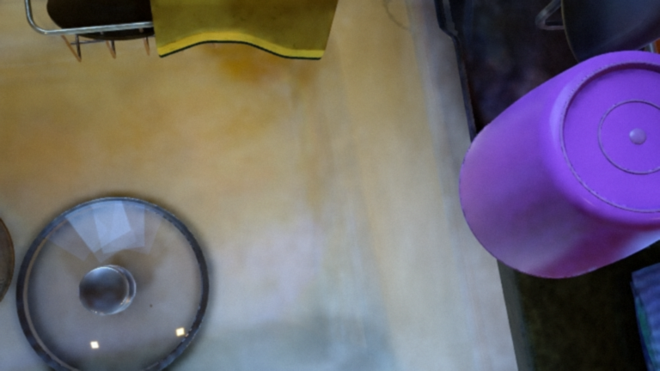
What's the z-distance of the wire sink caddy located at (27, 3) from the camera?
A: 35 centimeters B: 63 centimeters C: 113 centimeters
A
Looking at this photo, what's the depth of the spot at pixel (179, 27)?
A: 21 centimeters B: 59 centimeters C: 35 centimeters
C
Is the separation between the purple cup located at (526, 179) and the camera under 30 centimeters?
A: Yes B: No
A
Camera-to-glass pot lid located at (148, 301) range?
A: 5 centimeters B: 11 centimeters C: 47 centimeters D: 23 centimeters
C
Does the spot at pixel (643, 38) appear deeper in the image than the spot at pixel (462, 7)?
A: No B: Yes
A
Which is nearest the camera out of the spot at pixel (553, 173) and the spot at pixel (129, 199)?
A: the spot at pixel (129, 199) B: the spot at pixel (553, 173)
B
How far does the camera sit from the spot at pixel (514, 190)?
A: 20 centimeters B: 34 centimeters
A
